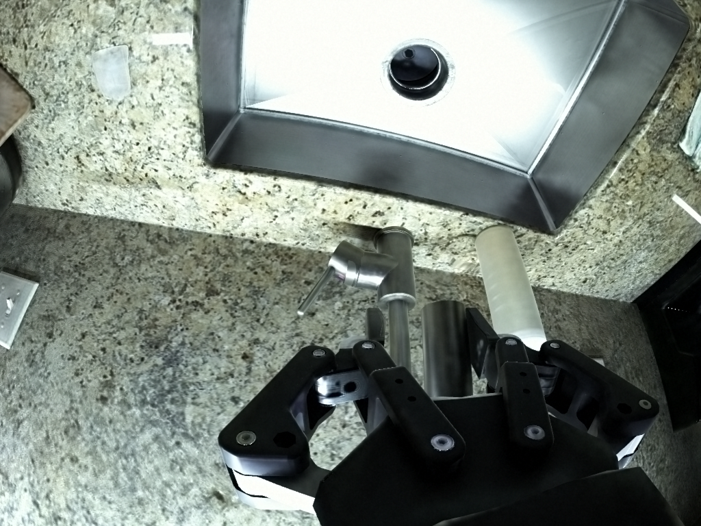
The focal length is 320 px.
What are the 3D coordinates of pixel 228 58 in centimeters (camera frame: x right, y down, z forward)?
(-15.9, -26.5, 33.7)

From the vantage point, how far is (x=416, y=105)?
44.7 centimetres

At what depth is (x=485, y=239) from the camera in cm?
41.3

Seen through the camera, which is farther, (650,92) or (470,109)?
(470,109)

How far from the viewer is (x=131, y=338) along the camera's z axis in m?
0.330

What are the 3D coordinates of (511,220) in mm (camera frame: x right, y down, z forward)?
(233, -61, 423)

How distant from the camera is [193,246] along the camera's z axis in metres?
0.433

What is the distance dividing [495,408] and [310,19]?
0.465m

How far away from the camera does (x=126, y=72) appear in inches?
9.77

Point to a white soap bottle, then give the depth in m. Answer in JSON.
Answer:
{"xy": [494, 244], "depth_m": 0.398}

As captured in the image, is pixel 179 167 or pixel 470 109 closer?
pixel 179 167

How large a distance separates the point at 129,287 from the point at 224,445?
0.409m

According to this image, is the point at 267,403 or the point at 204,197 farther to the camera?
the point at 204,197

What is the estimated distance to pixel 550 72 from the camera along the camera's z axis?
365mm

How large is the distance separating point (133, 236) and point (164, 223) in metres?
0.056

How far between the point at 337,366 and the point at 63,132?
0.491 m

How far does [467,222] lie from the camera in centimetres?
41.9

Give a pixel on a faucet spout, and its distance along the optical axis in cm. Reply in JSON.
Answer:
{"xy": [439, 332], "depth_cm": 14.4}

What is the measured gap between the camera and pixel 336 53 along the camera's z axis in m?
0.387
